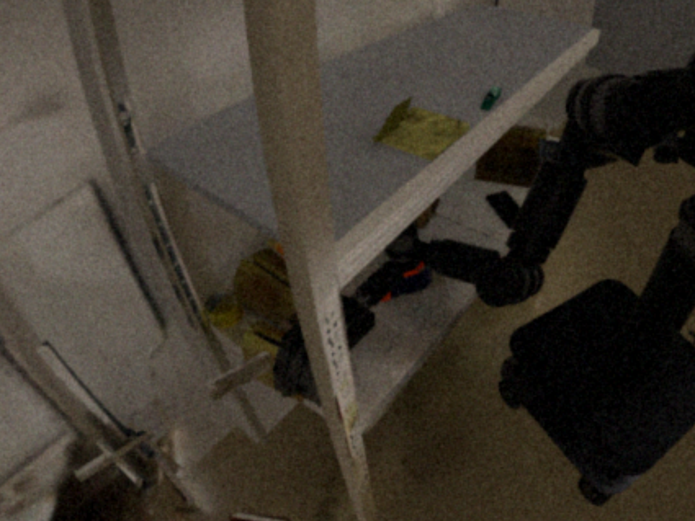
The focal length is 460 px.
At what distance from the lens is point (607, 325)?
1.387 metres

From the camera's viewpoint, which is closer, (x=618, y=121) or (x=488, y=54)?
(x=618, y=121)

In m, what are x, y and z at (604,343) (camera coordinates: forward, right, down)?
(1.338, 0.827, 0.299)

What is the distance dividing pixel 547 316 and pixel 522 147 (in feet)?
1.885

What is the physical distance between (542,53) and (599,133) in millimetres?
679

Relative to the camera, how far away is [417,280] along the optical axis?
1.134 meters

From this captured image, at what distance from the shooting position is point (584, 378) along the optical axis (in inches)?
49.67

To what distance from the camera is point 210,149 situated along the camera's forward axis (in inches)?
30.84

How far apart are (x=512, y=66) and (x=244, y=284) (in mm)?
856

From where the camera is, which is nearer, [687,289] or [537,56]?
[687,289]

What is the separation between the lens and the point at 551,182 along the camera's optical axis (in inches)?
25.13

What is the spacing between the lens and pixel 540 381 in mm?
1280

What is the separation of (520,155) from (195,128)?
1003 mm

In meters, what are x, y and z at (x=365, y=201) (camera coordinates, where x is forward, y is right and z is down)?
(0.645, 0.025, -0.083)

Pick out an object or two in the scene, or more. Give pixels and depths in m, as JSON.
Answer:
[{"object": "yellow-green flat square", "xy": [437, 128], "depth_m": 0.776}]

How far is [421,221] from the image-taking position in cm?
130.0

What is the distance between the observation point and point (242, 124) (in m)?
0.844
